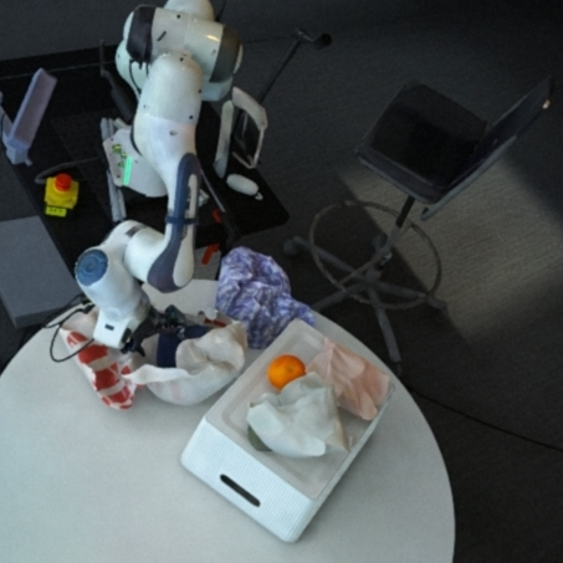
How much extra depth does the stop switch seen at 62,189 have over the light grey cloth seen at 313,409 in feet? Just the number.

1.4

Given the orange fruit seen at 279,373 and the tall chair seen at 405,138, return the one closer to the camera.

orange fruit

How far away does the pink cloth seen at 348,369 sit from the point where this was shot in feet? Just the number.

6.1

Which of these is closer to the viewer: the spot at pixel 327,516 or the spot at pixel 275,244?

spot at pixel 327,516

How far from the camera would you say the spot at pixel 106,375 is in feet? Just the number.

6.3

